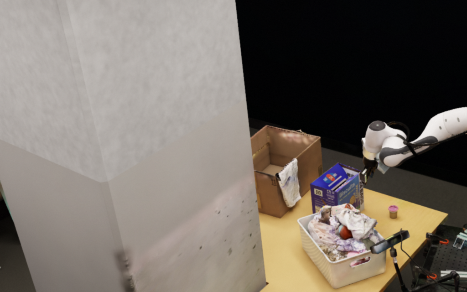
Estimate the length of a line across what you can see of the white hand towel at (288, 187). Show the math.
Real size ≈ 23.8 cm
Opposite edges: (286, 164), (290, 207)
Apparent size = √((290 - 286)² + (207 - 164)²) = 43 px
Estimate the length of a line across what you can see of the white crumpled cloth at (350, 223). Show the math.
Real size ≈ 16.3 cm
Opposite edges: (338, 219), (372, 232)
Apparent size = √((372 - 338)² + (232 - 219)²) = 36 px
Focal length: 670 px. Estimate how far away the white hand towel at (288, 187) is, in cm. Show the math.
Distance = focal length · real size / apparent size = 670 · 23.8 / 43 = 370.8 cm
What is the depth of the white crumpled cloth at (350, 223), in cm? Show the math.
Distance = focal length · real size / apparent size = 670 · 16.3 / 36 = 303.4 cm
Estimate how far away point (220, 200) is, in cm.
271.1
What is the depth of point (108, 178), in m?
2.223
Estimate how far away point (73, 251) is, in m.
2.601
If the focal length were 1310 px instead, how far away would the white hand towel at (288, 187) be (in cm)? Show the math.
Distance = focal length · real size / apparent size = 1310 · 23.8 / 43 = 725.1 cm
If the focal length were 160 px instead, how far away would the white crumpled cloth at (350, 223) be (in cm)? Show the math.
Distance = focal length · real size / apparent size = 160 · 16.3 / 36 = 72.4 cm
